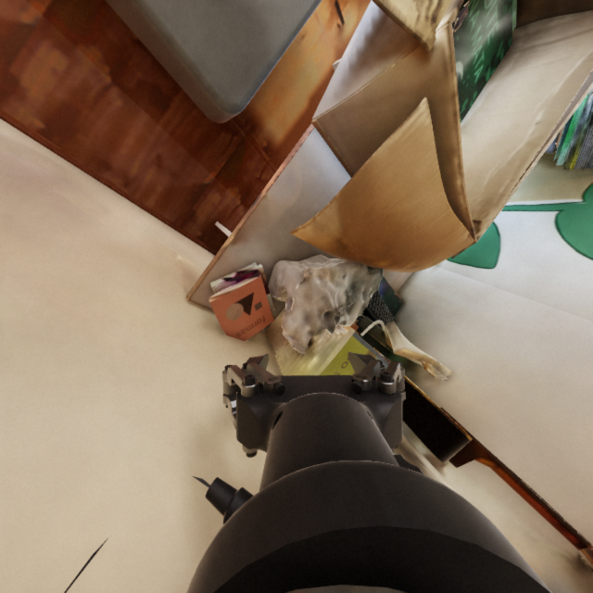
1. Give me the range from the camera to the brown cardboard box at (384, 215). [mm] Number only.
261
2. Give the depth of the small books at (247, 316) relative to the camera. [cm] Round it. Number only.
34
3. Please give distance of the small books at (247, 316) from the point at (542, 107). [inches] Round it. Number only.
25
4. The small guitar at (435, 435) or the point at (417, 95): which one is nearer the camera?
point at (417, 95)
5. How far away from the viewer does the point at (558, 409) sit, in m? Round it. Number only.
0.41
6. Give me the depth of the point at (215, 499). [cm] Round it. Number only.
6
